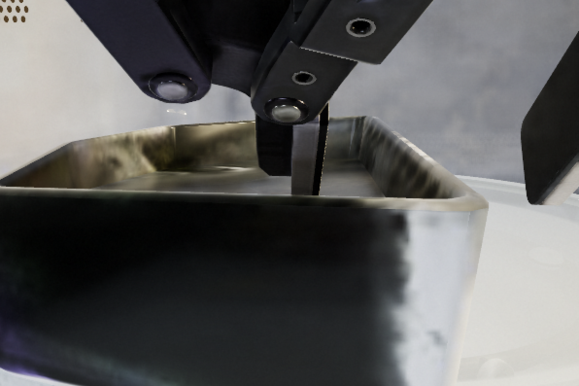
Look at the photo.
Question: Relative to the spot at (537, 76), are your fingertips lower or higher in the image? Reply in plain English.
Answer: In the image, the fingertips appear lower than the spot at (537, 76).

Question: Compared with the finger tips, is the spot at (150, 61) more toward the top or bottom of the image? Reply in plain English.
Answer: The spot at (150, 61) is closer to the top edge than the finger tips.

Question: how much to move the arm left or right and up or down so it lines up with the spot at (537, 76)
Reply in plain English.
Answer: 0.105 metres to the right and 0.138 metres up in the end effector's frame.

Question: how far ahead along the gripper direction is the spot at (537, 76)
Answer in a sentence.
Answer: The spot at (537, 76) is 0.176 metres ahead.

